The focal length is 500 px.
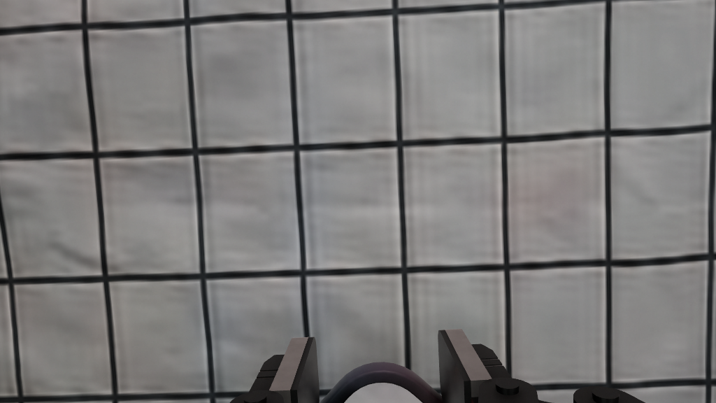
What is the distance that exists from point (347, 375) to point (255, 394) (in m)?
0.048

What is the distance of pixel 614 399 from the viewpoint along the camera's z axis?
9.9 cm

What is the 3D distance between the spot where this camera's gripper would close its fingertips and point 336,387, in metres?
0.014

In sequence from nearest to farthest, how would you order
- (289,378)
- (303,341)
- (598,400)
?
(598,400) < (289,378) < (303,341)

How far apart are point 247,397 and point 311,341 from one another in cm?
3.9

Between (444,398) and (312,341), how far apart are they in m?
0.042

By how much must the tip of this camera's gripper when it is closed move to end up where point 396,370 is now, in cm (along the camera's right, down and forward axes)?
(0.5, 0.0, 0.0)

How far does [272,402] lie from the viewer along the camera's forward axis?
0.358 ft

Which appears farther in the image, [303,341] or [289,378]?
[303,341]

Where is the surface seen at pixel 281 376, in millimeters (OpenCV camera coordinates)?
(-19, 43, 124)

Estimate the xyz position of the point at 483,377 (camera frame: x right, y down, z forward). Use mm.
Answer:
(29, 41, 117)

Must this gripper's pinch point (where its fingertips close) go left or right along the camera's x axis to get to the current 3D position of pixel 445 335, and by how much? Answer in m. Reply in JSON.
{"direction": "right", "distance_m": 0.019}

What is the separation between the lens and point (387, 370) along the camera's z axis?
148 millimetres

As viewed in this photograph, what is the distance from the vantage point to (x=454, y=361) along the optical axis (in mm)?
127

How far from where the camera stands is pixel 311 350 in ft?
0.470

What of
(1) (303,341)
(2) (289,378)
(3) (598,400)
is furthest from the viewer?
(1) (303,341)

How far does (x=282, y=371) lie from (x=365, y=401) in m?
0.035

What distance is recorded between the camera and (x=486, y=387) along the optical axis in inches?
4.33

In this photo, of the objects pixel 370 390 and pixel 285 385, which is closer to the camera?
pixel 285 385

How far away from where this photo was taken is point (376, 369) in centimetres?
14.9

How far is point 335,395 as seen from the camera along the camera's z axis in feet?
0.489

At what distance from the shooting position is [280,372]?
12.6cm

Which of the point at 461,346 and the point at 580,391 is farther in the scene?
the point at 461,346

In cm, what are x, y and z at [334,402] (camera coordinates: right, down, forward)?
(-0.7, 6.0, 14.9)

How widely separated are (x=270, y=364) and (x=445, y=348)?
0.161 ft
